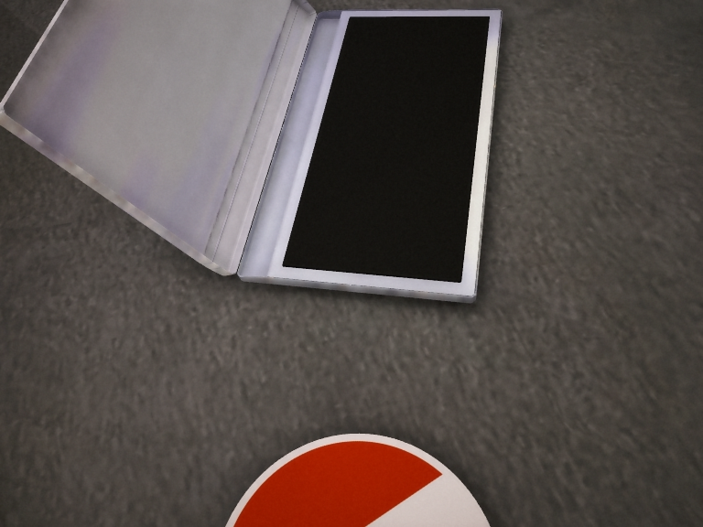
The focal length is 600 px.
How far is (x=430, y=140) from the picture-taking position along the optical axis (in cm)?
31.0

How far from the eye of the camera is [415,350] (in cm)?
26.3

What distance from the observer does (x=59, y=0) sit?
0.440m

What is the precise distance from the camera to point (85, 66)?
0.243 m

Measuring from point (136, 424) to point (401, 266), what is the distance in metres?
0.138

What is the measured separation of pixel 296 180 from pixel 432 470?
0.538 ft

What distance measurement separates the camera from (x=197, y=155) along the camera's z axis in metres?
0.289

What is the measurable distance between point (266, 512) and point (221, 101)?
0.201 meters

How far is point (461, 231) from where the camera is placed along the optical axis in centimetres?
28.0

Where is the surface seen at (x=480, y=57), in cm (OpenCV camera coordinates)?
(7.2, -11.6, 33.5)

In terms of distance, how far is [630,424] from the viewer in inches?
9.24

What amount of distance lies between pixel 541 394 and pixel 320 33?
25.8 cm

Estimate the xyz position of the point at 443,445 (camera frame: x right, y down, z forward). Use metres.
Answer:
(0.037, 0.074, 0.241)

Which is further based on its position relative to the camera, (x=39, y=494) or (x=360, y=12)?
(x=360, y=12)

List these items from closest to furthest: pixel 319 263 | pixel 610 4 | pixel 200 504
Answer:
1. pixel 200 504
2. pixel 319 263
3. pixel 610 4

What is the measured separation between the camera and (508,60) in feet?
1.127

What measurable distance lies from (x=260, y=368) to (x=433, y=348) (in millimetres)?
78

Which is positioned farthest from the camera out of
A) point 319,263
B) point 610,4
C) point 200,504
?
point 610,4

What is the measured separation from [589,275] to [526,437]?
8.0 cm

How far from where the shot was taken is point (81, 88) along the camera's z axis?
0.789ft

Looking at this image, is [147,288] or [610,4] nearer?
[147,288]

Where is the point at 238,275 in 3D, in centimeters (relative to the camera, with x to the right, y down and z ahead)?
(-5.5, 0.6, 29.0)
